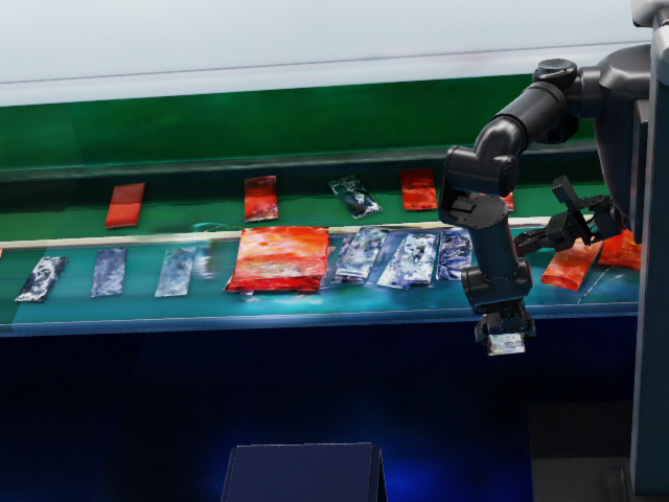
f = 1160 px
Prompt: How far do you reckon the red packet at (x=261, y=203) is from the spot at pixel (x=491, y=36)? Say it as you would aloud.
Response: eighty centimetres

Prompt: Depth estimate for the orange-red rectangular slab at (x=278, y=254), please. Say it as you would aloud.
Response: two hundred eighty-six centimetres

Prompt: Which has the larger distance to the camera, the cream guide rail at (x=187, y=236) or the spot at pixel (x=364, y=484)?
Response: the cream guide rail at (x=187, y=236)

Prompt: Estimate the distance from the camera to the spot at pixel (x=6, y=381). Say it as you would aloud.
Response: three hundred seventy-four centimetres

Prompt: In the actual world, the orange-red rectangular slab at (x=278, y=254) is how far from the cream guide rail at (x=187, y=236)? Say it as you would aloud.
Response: twenty-eight centimetres

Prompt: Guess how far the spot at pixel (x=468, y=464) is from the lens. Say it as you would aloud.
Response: three hundred twenty-three centimetres

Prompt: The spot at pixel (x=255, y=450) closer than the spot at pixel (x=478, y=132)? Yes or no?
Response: yes

